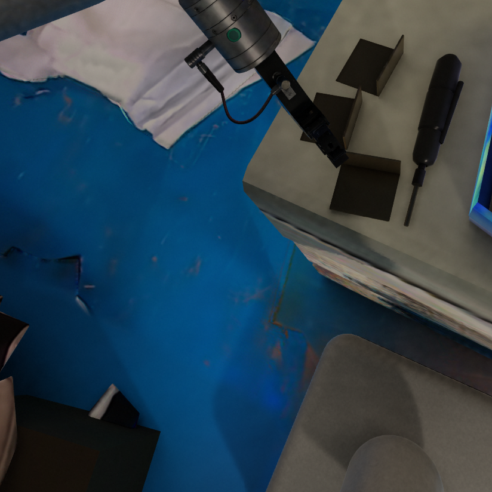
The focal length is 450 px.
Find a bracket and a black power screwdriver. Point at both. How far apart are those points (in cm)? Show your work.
Bracket: pixel (377, 188), depth ≈ 58.8 cm
Black power screwdriver: pixel (423, 157), depth ≈ 56.2 cm
Offset across the image ≈ 6.5 cm
Depth offset = 58.8 - 56.2 = 2.6 cm
Distance = sqrt(offset across the image^2 + depth offset^2) = sqrt(6.5^2 + 2.6^2) = 7.0 cm
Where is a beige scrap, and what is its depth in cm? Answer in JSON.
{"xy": [3, 441], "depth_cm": 104.6}
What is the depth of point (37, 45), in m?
1.885
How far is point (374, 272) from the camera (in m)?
0.758
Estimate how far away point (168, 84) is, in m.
1.706
